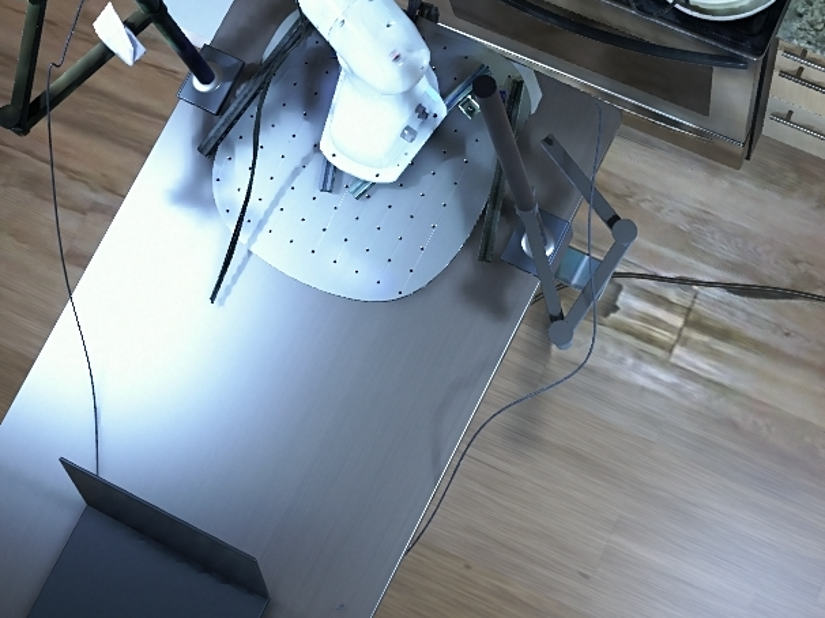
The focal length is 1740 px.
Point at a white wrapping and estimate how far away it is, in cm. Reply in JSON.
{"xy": [115, 31], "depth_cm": 253.1}
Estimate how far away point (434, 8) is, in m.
2.96
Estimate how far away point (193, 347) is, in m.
2.78
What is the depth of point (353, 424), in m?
2.73
